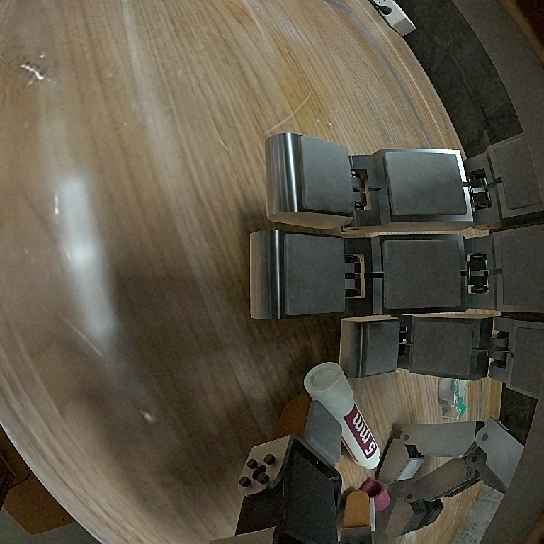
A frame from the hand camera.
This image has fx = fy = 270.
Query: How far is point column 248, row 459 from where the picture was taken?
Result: 8.5 cm
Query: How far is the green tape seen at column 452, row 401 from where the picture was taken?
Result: 21.0 cm
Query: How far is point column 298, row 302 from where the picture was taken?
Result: 8.5 cm
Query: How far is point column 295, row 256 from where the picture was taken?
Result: 8.5 cm
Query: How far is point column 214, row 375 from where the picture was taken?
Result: 10.9 cm
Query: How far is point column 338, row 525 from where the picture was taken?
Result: 13.9 cm
